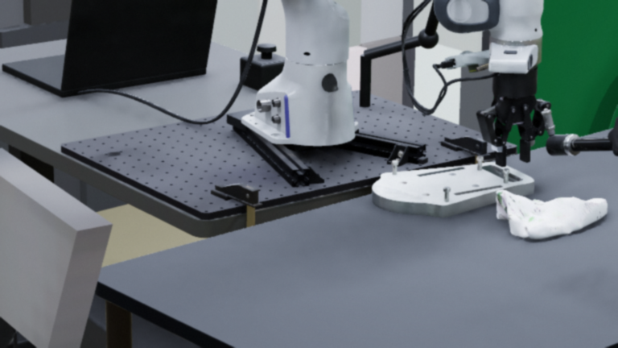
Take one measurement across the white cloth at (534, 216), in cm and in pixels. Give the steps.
True span ≈ 15.9 cm
Opposite edges: (497, 213), (596, 221)
Span in the image = √((596 − 497)² + (221 − 213)²) = 99 px
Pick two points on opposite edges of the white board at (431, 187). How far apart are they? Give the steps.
True span ≈ 28.1 cm
Opposite edges: (371, 191), (534, 182)
Span in the image = √((534 − 371)² + (191 − 182)²) = 163 px
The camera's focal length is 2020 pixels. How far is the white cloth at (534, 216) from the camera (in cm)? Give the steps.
Distance from the camera = focal length × true span ÷ span in the image = 2020 × 15.9 ÷ 99 = 324.4 cm
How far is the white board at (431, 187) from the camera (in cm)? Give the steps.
Distance from the camera = focal length × true span ÷ span in the image = 2020 × 28.1 ÷ 163 = 348.2 cm
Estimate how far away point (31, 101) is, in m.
3.93
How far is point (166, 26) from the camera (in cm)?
402.1
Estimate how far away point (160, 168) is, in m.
3.48
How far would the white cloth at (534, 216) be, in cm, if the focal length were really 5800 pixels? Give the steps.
Distance from the camera = focal length × true span ÷ span in the image = 5800 × 15.9 ÷ 99 = 931.5 cm
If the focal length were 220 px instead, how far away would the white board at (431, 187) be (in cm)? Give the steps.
Distance from the camera = focal length × true span ÷ span in the image = 220 × 28.1 ÷ 163 = 37.9 cm
